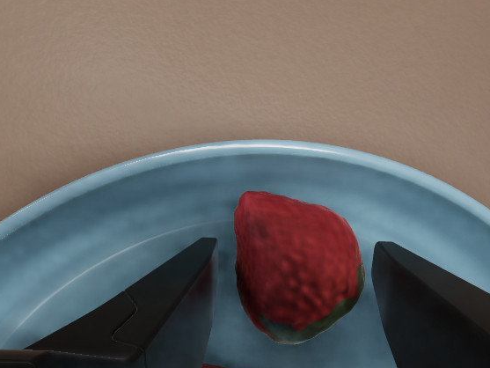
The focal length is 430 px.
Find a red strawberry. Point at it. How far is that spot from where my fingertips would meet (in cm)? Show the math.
Where the fingertips would meet: at (295, 259), depth ≈ 11.0 cm
Red strawberry: at (303, 261), depth ≈ 9.4 cm
Ahead = object depth - fingertip depth = 9.4 - 11.0 = -1.6 cm
Right of the fingertips ≈ 0.1 cm
Down from the fingertips ≈ -0.3 cm
Distance = √(ahead² + right² + down²) = √((-1.6)² + 0.1² + (-0.3)²) = 1.6 cm
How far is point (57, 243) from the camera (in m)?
0.10
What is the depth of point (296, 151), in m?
0.10
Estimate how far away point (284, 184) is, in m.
0.11
